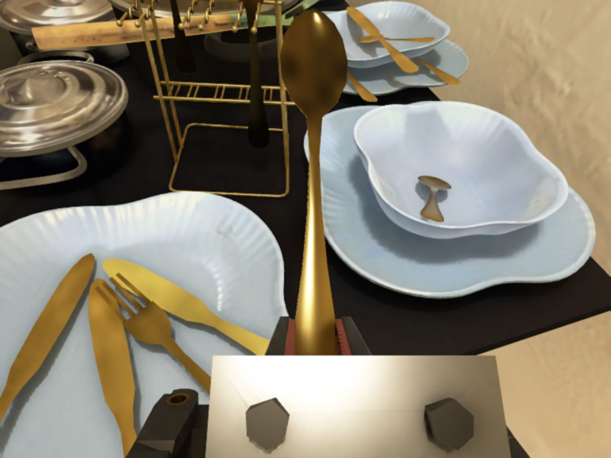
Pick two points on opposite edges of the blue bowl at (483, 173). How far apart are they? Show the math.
Physical size ≈ 16.7 cm
Edges: (368, 174), (551, 162)
Size in pixels = √((551 − 368)² + (174 − 162)²) = 183 px
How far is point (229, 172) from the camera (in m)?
0.386
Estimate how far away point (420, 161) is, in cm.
39.4
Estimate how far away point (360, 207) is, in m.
0.357
